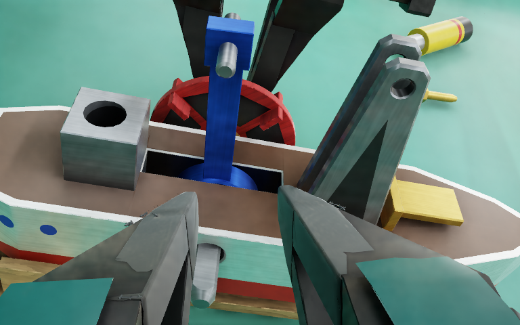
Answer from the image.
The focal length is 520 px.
sensor-to-yellow cylinder distance ... 40.7 centimetres
the pin at x=437, y=97 sideways distance from gripper ... right: 14.7 centimetres
the spot at x=251, y=233 position wrt fingertips ... right: 0.5 centimetres, down: 3.1 centimetres, forward: 2.0 centimetres
in-plane offset from the gripper's centerline to the spot at x=435, y=203 ... right: 8.0 centimetres, down: 3.4 centimetres
lens-to-pin at x=437, y=97 distance ... 37.1 centimetres
